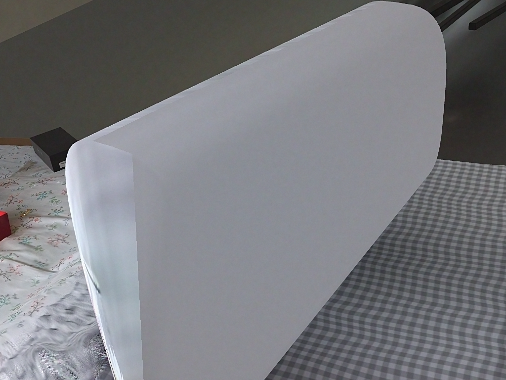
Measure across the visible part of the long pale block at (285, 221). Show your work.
Physical span ≈ 43.5 cm
Opposite edges: (216, 75), (324, 304)
Apparent span = √((324 - 216)² + (304 - 75)²) = 253 px
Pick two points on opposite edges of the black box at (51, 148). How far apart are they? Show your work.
Physical span ≈ 10.9 cm
Opposite edges: (41, 159), (67, 132)
Apparent span = √((67 - 41)² + (159 - 132)²) = 37 px
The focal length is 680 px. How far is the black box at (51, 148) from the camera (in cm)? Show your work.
Distance = focal length × physical span / apparent span = 680 × 10.9 / 37 = 200.3 cm
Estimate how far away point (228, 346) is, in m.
0.950
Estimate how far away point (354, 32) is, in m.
1.320
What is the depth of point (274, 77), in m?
1.122
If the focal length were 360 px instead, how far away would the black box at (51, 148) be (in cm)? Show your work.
Distance = focal length × physical span / apparent span = 360 × 10.9 / 37 = 106.1 cm
